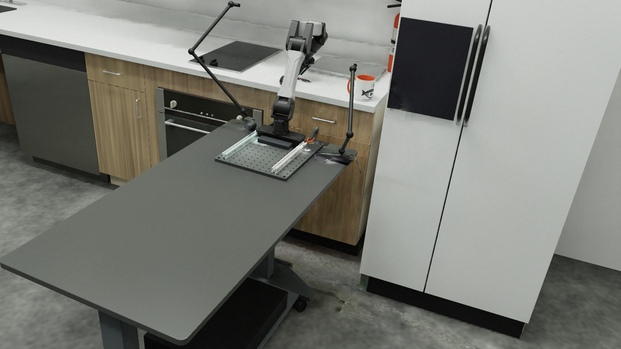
Could you estimate how far the point at (218, 307) is from the camera? I need it in meters. Answer in a sentence.
=> From the look of it, the point at (218, 307) is 1.3 m from the camera.
is the point at (98, 85) closer than 6.7 m to the camera
=> Yes.
For this image, determine the depth of the point at (578, 148). I need it in meters. Answer in a sentence.
=> The point at (578, 148) appears at a camera distance of 1.9 m.
Which is nearest the camera out of the point at (195, 277) and the point at (430, 1)? Answer in a sentence.
=> The nearer to the camera, of the point at (195, 277) and the point at (430, 1), is the point at (195, 277).
Of the two, the point at (191, 341) and the point at (380, 219), which one is farther back? Answer in a sentence.
=> In this photo, of the point at (191, 341) and the point at (380, 219), the more distant one is the point at (380, 219).
